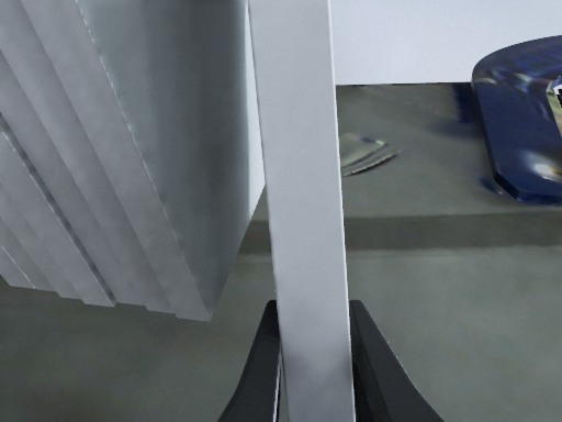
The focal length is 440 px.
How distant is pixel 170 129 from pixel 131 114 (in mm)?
23

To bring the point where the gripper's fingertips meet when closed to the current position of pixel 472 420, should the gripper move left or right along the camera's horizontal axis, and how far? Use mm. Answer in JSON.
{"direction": "right", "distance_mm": 129}

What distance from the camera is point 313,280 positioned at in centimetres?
9.8

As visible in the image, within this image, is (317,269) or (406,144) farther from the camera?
(406,144)

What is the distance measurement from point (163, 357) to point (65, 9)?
1.121ft

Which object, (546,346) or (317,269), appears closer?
(317,269)

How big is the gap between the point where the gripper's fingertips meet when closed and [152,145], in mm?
71

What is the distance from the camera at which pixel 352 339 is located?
0.365ft

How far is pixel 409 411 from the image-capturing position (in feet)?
0.265

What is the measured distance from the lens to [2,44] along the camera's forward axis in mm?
120

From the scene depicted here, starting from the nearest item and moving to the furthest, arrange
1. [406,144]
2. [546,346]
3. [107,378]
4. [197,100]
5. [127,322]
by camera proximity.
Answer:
[197,100], [546,346], [107,378], [127,322], [406,144]

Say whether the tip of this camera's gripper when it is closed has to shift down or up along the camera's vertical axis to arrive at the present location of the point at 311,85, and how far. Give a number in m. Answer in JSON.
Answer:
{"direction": "up", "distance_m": 0.053}

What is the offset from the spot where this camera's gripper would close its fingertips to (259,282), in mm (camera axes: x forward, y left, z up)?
(316, 30, -43)

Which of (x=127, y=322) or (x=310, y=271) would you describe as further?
(x=127, y=322)

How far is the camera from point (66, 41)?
0.367ft

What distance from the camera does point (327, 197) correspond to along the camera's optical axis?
9.4 cm

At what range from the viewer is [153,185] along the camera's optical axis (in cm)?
14.0

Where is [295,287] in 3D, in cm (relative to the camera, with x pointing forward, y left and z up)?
(9.8, -0.3, -1.7)

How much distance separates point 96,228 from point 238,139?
7.7cm

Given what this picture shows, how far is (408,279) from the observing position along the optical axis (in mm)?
416

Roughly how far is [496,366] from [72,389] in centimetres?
35.1

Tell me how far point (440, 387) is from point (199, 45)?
0.996 ft

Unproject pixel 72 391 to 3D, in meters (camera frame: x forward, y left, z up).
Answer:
(0.381, 0.179, -0.155)

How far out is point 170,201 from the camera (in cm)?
15.1

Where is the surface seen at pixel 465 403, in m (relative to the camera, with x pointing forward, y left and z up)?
(0.328, -0.137, -0.142)

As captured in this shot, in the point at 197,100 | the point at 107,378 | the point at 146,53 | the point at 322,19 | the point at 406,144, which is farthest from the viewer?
the point at 406,144

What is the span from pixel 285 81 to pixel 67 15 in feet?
0.196
